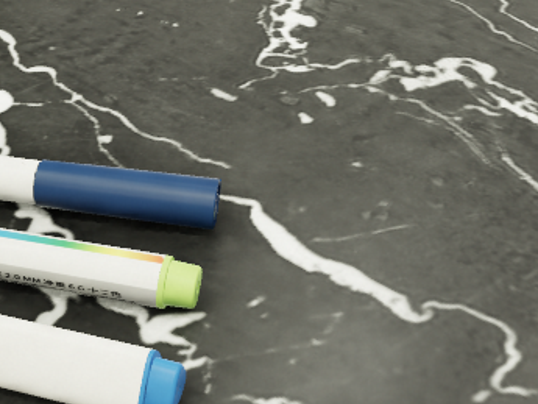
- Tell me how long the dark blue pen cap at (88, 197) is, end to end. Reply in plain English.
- Maybe 41 millimeters.
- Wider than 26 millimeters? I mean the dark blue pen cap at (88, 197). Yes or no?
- no
